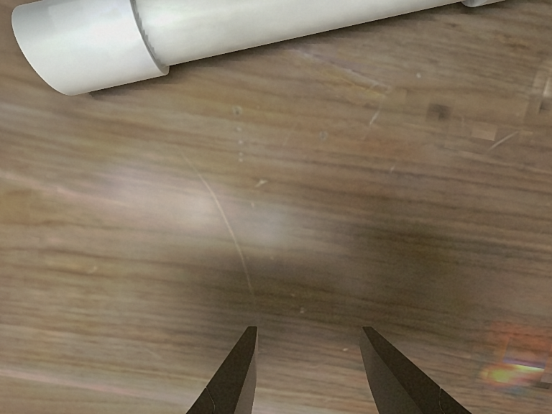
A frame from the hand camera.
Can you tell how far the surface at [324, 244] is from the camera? 5.7 inches
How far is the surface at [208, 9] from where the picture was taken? 4.0 inches
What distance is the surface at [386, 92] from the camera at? 5.3 inches
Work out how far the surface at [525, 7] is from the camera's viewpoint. 5.2 inches
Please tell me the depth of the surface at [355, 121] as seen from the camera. 5.4 inches
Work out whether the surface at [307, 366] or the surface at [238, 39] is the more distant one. the surface at [307, 366]
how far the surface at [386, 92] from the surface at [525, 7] 3.1 inches
